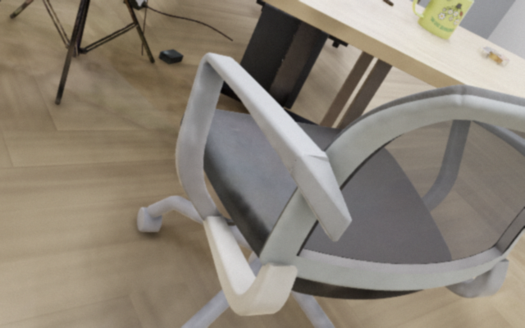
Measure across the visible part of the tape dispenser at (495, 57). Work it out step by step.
True size ≈ 7.7 cm
Edge pixels: (478, 48), (507, 63)
Apparent size = √((507 − 478)² + (63 − 48)²) = 33 px
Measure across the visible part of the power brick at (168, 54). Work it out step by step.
True size ≈ 9.0 cm
Edge pixels: (161, 50), (180, 62)
Apparent size = √((180 − 161)² + (62 − 50)²) = 22 px
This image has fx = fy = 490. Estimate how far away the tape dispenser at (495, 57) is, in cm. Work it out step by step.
Depth = focal length × true size ÷ apparent size = 490 × 7.7 ÷ 33 = 114.3 cm
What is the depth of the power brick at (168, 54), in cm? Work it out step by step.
Depth = focal length × true size ÷ apparent size = 490 × 9.0 ÷ 22 = 200.5 cm
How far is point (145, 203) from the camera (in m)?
1.31
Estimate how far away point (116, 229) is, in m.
1.21
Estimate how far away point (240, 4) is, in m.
2.86
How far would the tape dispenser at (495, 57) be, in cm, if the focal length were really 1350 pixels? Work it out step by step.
Depth = focal length × true size ÷ apparent size = 1350 × 7.7 ÷ 33 = 315.0 cm
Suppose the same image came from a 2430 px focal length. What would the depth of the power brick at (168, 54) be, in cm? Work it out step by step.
Depth = focal length × true size ÷ apparent size = 2430 × 9.0 ÷ 22 = 994.1 cm
